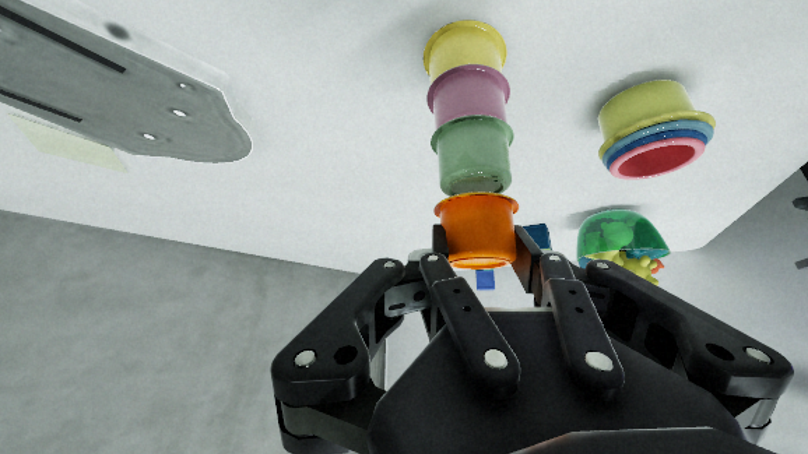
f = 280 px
[request] What's the forward offset of the multicolour stacked cups at (632, 104) from the fingertips along the tool axis? No need to be exact.
[reply] About 9 centimeters, forward only.
[request] Where's the red stacking cup at (650, 162) relative to the claw, left or right?
[reply] Right, judging by the image.
[request] up or down in the cam view to aim at the multicolour stacked cups at (632, 104)
[reply] Up.
[request] Give the straight-line distance between the yellow stacking cup at (475, 42) and the tool tip. No need to be exact.
[reply] About 13 centimeters straight-line.
[request] How much should the claw move across and up or down to aim at the grey metal plate at (160, 98)? No need to be exact.
[reply] You'd go 25 centimeters left and 8 centimeters up.
[request] Should you shift left or right to be lined up with the multicolour stacked cups at (632, 104)?
[reply] Right, no doubt.
[request] If the gripper moves 20 centimeters in the direction it points, is it still short of the red stacking cup at (650, 162), or not? (Y/N)
[reply] N.
